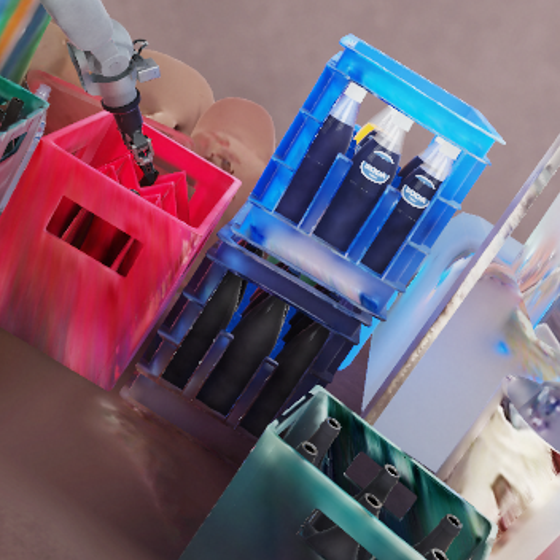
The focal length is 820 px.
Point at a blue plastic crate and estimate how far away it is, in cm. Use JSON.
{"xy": [479, 137], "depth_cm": 129.2}
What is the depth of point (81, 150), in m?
1.654
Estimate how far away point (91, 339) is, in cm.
143.0
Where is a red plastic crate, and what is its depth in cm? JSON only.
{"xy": [93, 242], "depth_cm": 150.4}
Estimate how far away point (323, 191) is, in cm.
134.7
